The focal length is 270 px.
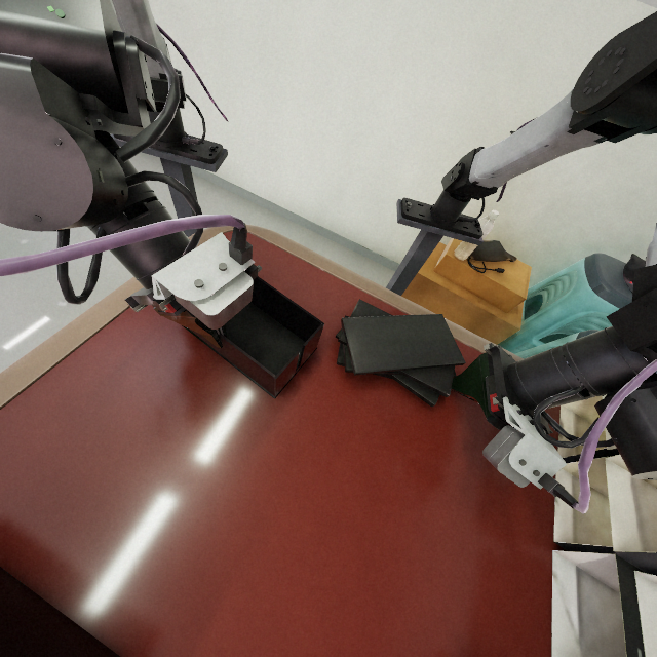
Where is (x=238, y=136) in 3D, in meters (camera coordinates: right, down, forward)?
(-0.503, -1.078, 1.492)

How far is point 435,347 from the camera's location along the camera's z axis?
392 millimetres

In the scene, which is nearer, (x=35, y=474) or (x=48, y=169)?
(x=48, y=169)

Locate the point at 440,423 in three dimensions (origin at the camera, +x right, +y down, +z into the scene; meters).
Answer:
(0.161, 0.136, 0.381)

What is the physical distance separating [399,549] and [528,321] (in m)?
1.307

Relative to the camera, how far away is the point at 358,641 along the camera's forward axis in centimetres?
24.8

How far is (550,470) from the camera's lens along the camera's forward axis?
9.94 inches

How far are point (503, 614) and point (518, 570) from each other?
4.8 cm

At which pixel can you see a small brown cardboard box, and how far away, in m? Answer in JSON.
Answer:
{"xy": [489, 286], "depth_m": 1.172}

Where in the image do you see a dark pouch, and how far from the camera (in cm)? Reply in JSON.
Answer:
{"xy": [499, 253], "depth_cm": 123.5}

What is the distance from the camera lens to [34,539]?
0.238m

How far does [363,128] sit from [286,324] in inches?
49.44

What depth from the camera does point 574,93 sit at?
0.295m

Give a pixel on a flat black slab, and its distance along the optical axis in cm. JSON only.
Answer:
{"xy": [376, 343], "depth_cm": 37.5}

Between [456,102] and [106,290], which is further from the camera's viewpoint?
[106,290]

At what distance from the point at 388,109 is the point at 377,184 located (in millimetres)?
308

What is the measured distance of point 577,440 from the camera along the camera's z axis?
0.256 meters

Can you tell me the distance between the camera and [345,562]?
276 mm

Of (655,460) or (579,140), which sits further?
(579,140)

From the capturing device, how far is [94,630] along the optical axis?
0.716ft
